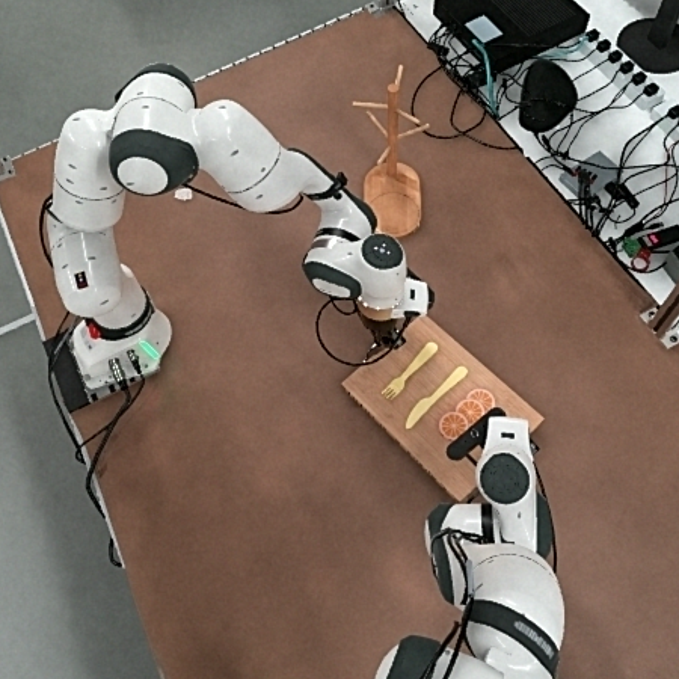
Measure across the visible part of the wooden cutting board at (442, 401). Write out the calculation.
Actual size ≈ 23.7 cm
Opposite edges: (400, 444), (481, 363)
Size in the image = √((481 - 400)² + (444 - 363)²) = 115 px
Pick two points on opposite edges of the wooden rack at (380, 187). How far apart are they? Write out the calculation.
Actual size ≈ 32.8 cm
Opposite edges: (387, 91), (406, 236)
Size in the image = √((406 - 387)² + (236 - 91)²) = 146 px
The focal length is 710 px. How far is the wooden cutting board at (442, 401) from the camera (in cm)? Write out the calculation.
Distance from the camera = focal length × actual size / size in the image = 710 × 23.7 / 115 = 146.3 cm
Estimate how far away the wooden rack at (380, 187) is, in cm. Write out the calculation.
Distance from the camera = focal length × actual size / size in the image = 710 × 32.8 / 146 = 159.5 cm
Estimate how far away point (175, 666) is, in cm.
126.2
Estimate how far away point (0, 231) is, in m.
2.689
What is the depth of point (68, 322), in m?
1.612
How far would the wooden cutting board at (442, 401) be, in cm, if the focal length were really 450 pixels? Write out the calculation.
Distance from the camera = focal length × actual size / size in the image = 450 × 23.7 / 115 = 92.7 cm
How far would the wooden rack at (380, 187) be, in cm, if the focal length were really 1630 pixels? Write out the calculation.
Distance from the camera = focal length × actual size / size in the image = 1630 × 32.8 / 146 = 366.2 cm
